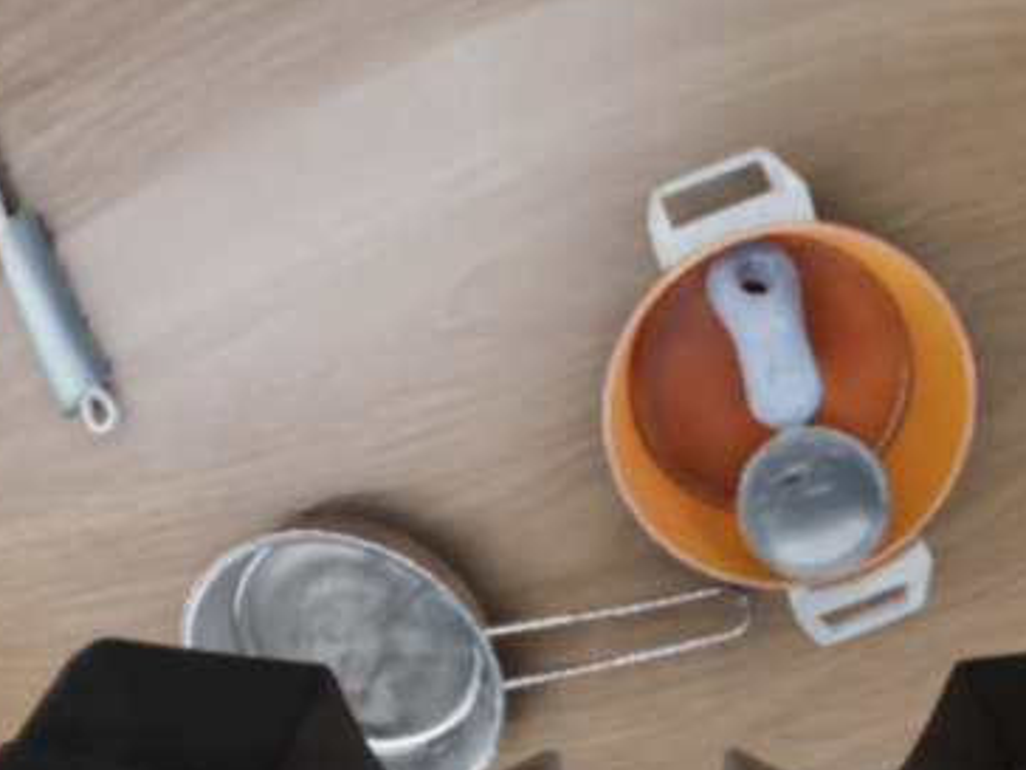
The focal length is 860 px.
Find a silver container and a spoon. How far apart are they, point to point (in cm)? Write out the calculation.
Silver container: pixel (339, 576), depth ≈ 23.6 cm
Spoon: pixel (810, 503), depth ≈ 20.7 cm
Offset in the image plane ≈ 13.3 cm
Depth offset = 23.6 - 20.7 = 2.9 cm
Distance = √(offset in the image plane² + depth offset²) = √(13.3² + 2.9²) = 13.6 cm
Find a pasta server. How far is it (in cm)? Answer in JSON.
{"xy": [63, 351], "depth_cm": 21.4}
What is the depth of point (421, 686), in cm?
24.2
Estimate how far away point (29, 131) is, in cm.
21.3
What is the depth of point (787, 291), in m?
0.198
